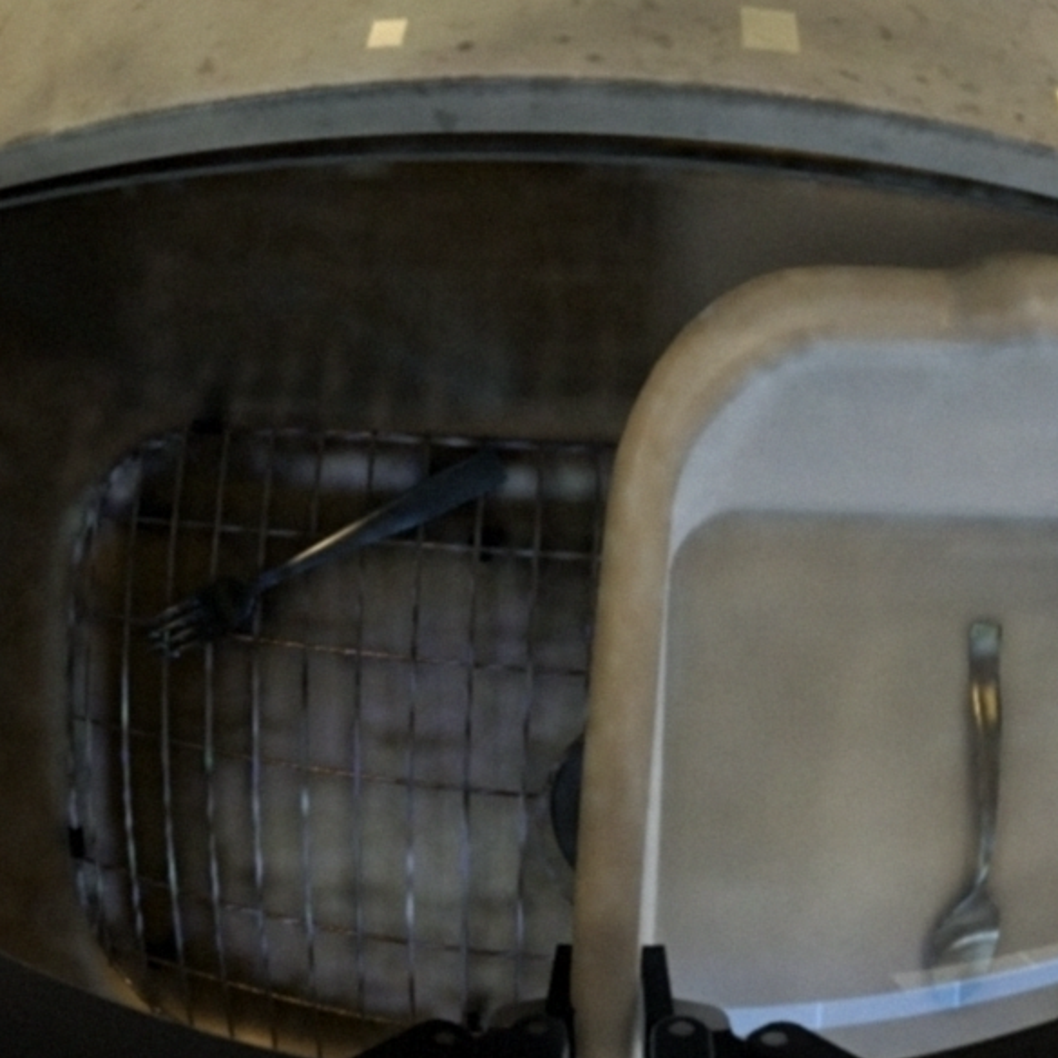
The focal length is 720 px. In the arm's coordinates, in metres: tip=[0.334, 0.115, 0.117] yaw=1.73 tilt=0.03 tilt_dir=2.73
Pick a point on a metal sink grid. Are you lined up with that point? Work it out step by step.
Metal sink grid: pixel (480, 549)
Spot straight below the gripper: (606, 795)
Gap right in the image ≈ -0.057 m
Gap up in the image ≈ 0.124 m
Image right, in the arm's axes = (cos(yaw), sin(yaw)) = (cos(1.73), sin(1.73)) = (-0.159, 0.987)
Image up, in the arm's axes = (-sin(yaw), cos(yaw)) = (-0.987, -0.159)
Move = gap right × image right + gap up × image up = -0.057 × (-0.159, 0.987) + 0.124 × (-0.987, -0.159) = (-0.113, -0.076) m
Target = tip + move = (0.334, 0.115) + (-0.113, -0.076) = (0.221, 0.039) m
Length of the move = √((-0.113)² + (-0.076)²) = 0.136 m
Lined up (within 0.02 m)? 0.136 ≥ 0.02, so no
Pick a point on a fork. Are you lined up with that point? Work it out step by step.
Fork: pixel (230, 593)
Spot straight below the gripper: (606, 795)
Gap right in the image ≈ -0.180 m
Gap up in the image ≈ 0.099 m
Image right, in the arm's axes = (cos(yaw), sin(yaw)) = (cos(1.73), sin(1.73)) = (-0.159, 0.987)
Image up, in the arm's axes = (-sin(yaw), cos(yaw)) = (-0.987, -0.159)
Move = gap right × image right + gap up × image up = -0.180 × (-0.159, 0.987) + 0.099 × (-0.987, -0.159) = (-0.069, -0.193) m
Target = tip + move = (0.334, 0.115) + (-0.069, -0.193) = (0.265, -0.078) m
Length of the move = √((-0.069)² + (-0.193)²) = 0.205 m
Lined up (within 0.02 m)? 0.205 ≥ 0.02, so no
